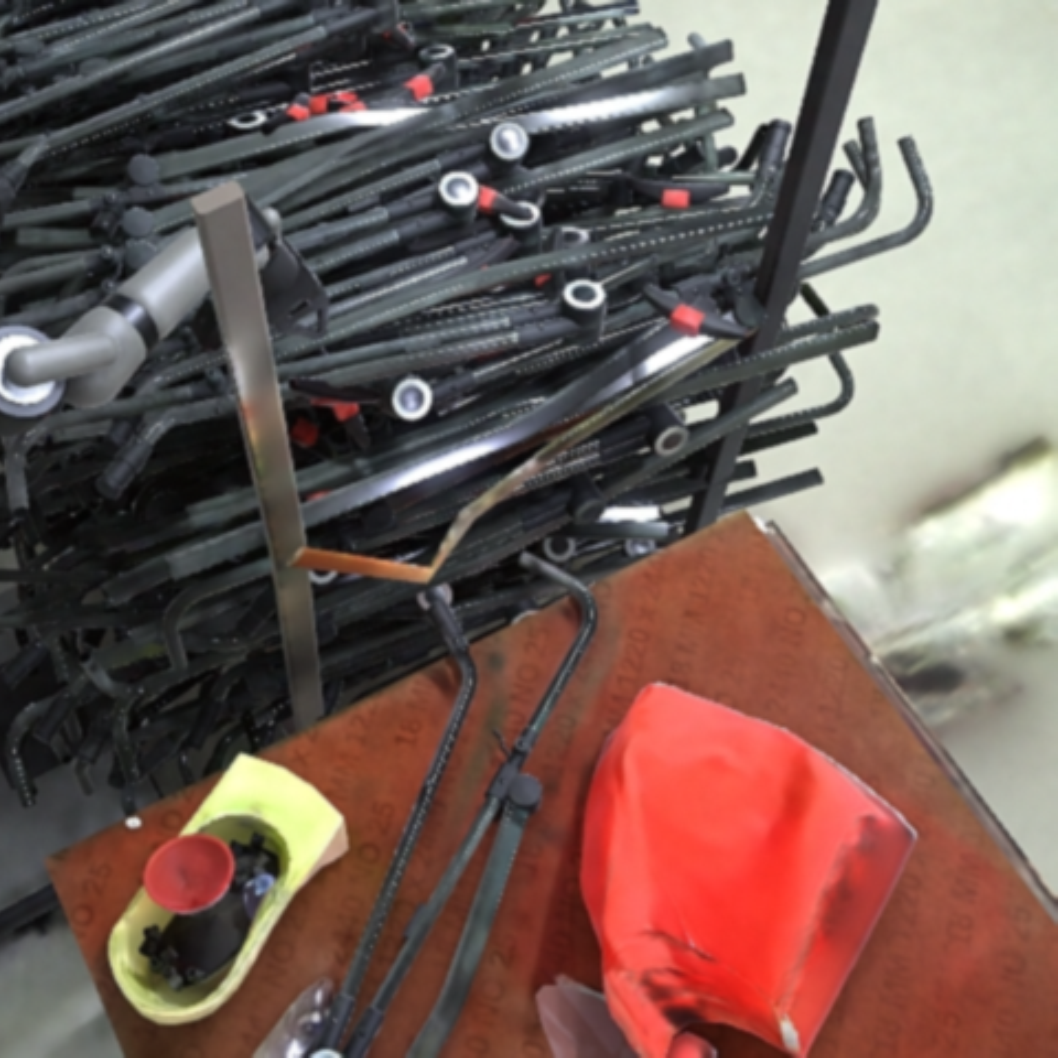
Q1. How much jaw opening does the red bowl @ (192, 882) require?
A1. About 0.3ft

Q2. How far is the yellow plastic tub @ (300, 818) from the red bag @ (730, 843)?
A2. About 1.6ft

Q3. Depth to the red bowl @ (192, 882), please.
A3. About 5.5ft

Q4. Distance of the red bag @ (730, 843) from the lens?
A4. About 5.4ft

